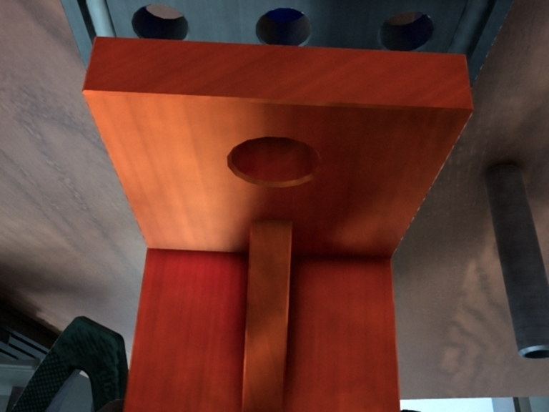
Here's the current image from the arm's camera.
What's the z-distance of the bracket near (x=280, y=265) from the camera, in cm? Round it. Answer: Estimated at 8cm.
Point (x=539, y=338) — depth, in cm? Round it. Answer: Around 26cm.
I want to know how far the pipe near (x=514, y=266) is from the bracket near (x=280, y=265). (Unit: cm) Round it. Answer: ~23cm
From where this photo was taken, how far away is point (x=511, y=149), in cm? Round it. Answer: Its depth is about 30cm.
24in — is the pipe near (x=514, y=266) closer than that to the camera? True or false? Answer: True
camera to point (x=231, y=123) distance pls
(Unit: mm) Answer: Roughly 62mm.
